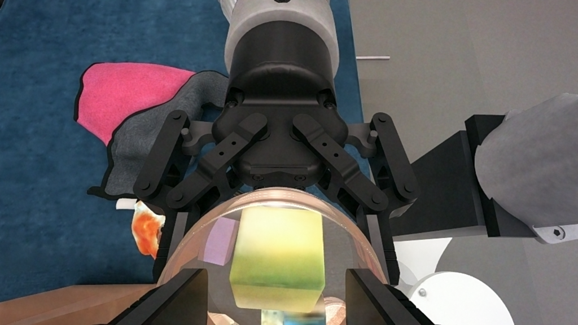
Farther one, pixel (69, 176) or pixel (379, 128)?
Pixel (69, 176).
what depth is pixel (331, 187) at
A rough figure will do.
15 cm.
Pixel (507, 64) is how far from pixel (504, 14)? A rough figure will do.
32 cm.
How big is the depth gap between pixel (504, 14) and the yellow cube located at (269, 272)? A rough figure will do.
131 cm.
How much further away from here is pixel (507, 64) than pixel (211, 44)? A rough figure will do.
86 cm.
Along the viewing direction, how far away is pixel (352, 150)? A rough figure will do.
39 cm.
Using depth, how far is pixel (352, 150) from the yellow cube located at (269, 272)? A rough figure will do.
31 cm.
